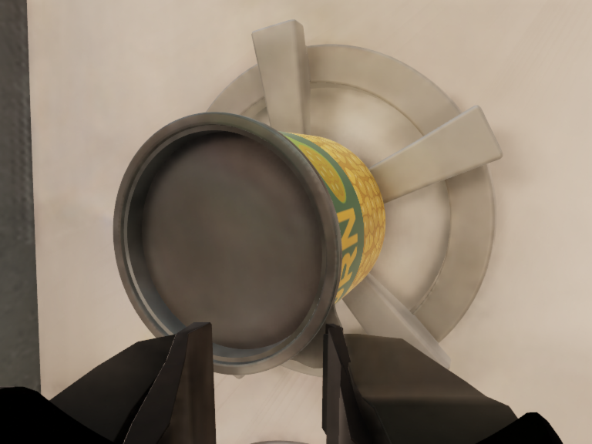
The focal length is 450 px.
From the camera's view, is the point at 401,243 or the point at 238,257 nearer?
the point at 238,257

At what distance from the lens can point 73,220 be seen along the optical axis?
0.239 meters

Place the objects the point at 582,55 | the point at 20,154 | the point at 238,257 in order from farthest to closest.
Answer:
the point at 20,154
the point at 582,55
the point at 238,257

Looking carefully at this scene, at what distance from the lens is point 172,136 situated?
0.111 meters

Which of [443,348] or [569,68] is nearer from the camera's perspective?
[569,68]

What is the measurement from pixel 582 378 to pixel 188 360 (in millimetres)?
144

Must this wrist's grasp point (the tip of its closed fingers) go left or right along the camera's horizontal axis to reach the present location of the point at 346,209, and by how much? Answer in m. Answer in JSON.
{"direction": "right", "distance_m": 0.018}

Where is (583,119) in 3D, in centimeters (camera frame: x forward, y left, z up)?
(14.1, -9.1, 3.2)

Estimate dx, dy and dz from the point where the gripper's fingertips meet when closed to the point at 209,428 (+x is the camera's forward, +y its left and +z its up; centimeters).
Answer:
(-0.5, 1.0, -0.7)

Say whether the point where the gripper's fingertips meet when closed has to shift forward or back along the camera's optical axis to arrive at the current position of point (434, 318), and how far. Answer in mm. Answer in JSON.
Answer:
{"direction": "forward", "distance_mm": 75}

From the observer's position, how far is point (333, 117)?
0.566 feet

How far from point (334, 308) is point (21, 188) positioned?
0.718 ft

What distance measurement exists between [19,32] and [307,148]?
20.6cm

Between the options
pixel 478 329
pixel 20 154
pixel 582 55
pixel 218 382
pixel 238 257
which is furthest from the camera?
pixel 20 154

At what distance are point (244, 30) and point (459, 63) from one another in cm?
8.7

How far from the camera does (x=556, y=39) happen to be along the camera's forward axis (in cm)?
14.1

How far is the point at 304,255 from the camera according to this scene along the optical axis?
107 millimetres

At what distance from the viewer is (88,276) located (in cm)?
24.0

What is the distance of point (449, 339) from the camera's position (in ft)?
0.545

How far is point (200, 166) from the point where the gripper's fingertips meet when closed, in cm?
5.8

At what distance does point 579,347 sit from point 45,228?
258 millimetres

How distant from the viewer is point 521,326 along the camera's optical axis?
0.156m

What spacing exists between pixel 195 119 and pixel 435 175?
7.6 centimetres

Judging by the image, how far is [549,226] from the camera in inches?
5.84

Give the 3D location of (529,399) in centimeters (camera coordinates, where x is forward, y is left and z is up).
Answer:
(15.7, -8.2, -6.3)

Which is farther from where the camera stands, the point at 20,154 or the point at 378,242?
the point at 20,154

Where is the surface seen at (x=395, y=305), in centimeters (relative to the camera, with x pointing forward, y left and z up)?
(15.3, -3.4, -2.9)
